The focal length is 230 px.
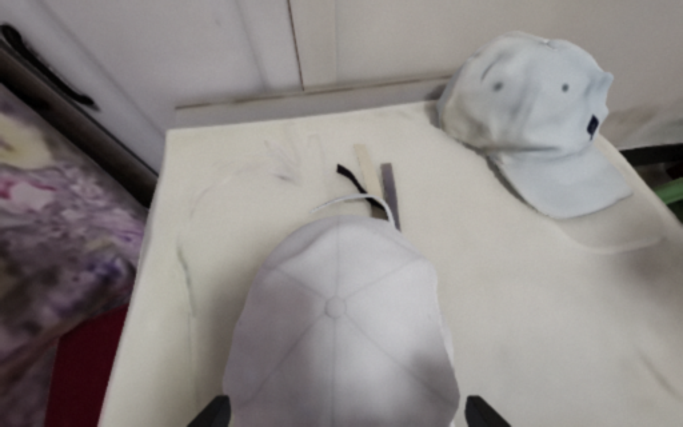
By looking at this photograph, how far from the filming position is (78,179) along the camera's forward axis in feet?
1.30

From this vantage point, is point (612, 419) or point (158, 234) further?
point (158, 234)

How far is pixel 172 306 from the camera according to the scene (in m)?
0.27

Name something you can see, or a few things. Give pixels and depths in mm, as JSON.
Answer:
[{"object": "pale blue cap", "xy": [516, 80], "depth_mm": 276}, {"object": "beige strip", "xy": [371, 178], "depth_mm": 342}, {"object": "white cap", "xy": [324, 300], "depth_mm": 117}]

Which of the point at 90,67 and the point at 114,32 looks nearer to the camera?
the point at 114,32

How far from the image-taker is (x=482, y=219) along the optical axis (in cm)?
31.2

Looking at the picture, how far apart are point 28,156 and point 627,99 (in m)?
1.27

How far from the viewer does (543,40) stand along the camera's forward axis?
0.28m

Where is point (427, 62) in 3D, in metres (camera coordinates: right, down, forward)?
(0.166, -0.293, 0.453)

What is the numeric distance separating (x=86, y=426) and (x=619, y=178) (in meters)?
0.86

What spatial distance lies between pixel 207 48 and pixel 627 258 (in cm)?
66.1

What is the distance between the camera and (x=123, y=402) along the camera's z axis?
23.1 cm

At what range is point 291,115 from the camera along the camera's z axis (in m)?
0.41

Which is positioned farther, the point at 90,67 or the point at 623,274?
the point at 90,67

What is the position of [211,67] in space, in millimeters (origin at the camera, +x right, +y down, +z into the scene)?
(-227, -255, 409)

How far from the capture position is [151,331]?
25.8 cm

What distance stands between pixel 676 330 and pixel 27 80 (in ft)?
3.09

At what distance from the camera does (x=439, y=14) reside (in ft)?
1.26
